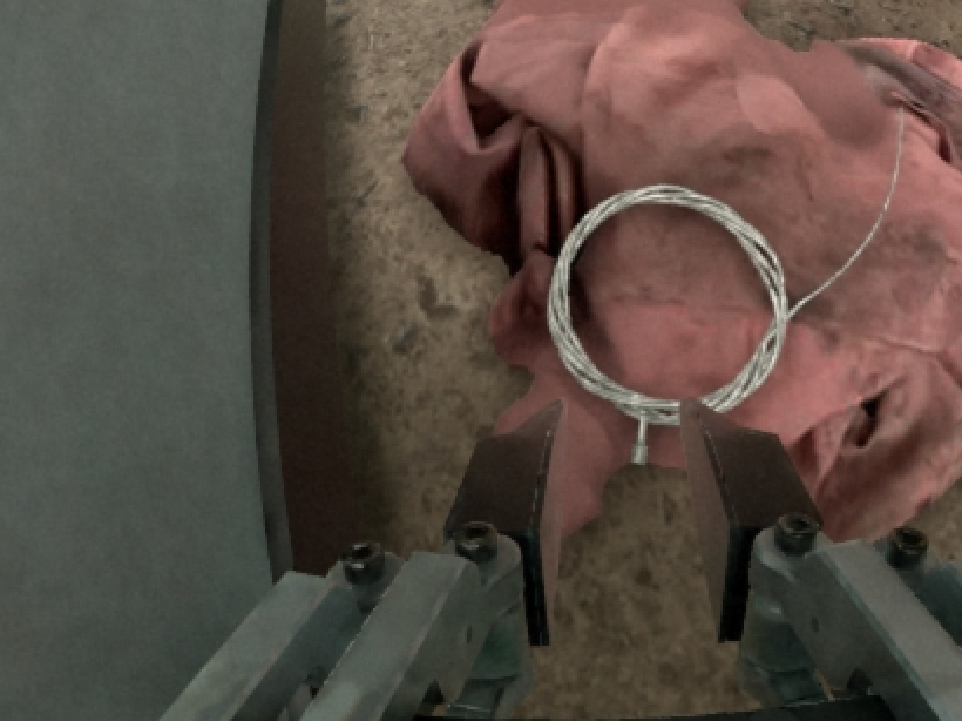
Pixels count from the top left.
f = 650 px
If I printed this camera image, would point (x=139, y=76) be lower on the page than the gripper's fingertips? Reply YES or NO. NO
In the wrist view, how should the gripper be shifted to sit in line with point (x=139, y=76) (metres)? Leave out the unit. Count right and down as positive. -0.122, -0.083
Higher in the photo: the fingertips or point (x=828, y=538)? the fingertips
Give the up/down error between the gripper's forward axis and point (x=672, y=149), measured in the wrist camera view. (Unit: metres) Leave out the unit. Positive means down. -0.053
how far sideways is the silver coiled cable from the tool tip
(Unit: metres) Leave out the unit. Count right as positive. -0.017
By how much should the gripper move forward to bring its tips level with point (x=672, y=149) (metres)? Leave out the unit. 0.124
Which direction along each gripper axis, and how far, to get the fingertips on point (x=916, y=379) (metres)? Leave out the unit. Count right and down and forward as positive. 0.106, 0.018, 0.069
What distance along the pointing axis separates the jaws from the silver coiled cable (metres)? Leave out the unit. 0.079
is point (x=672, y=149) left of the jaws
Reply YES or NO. NO
